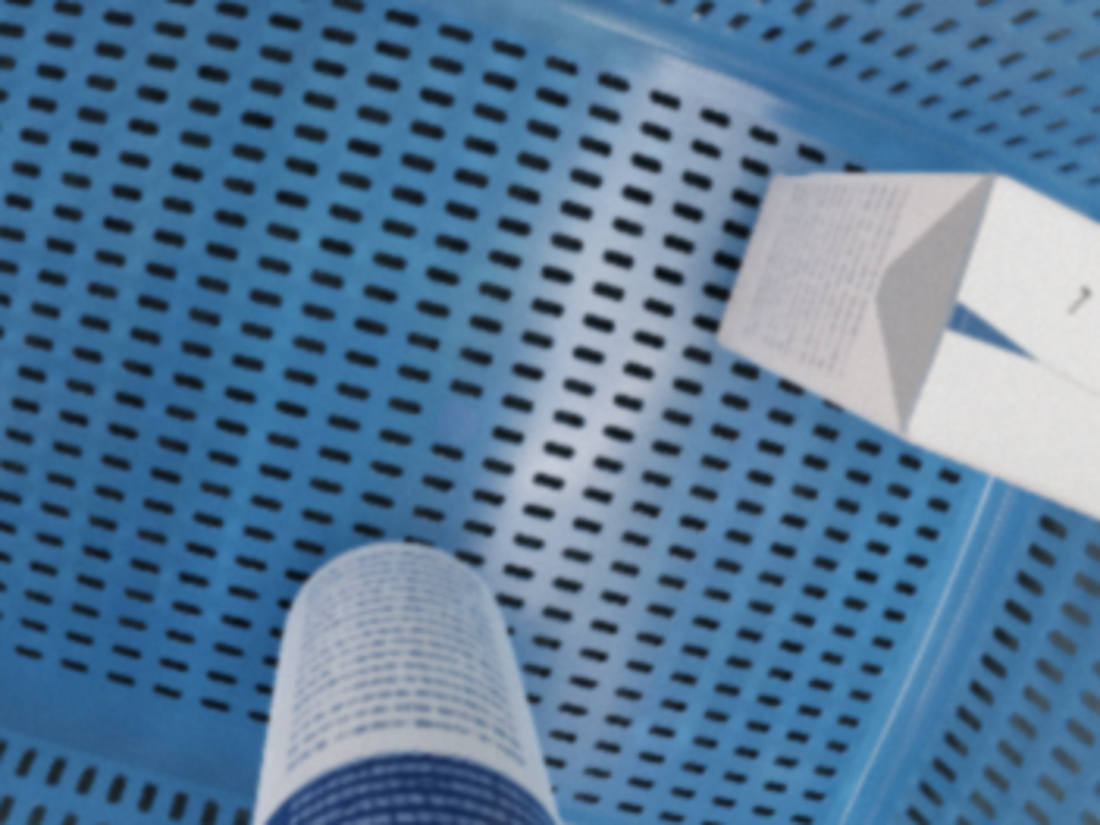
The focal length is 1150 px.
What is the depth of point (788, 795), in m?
0.285
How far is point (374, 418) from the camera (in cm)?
25.6
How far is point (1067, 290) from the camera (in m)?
0.143
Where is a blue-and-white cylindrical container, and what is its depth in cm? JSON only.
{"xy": [368, 748], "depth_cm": 16.3}
